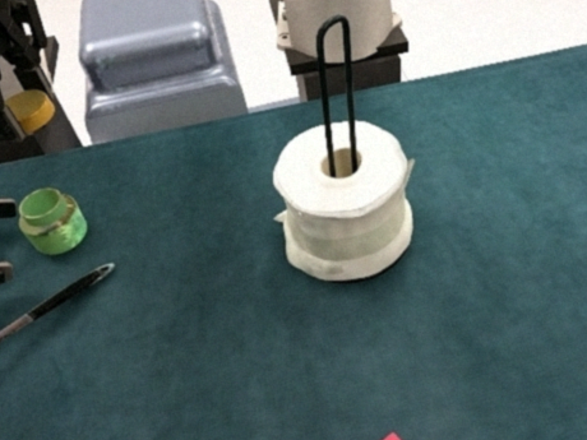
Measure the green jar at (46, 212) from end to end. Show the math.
True size ≈ 7.0 cm
Opposite edges: (32, 192), (70, 248)
Size in the image = sqrt((70 - 32)^2 + (248 - 192)^2) = 68 px
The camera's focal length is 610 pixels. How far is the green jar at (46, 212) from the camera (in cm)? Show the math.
Distance from the camera = focal length * true size / size in the image = 610 * 7.0 / 68 = 62.8 cm
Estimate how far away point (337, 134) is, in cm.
60.8
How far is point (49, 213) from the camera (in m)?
0.620
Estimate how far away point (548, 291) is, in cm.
58.2
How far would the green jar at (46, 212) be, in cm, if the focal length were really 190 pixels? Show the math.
Distance from the camera = focal length * true size / size in the image = 190 * 7.0 / 68 = 19.6 cm
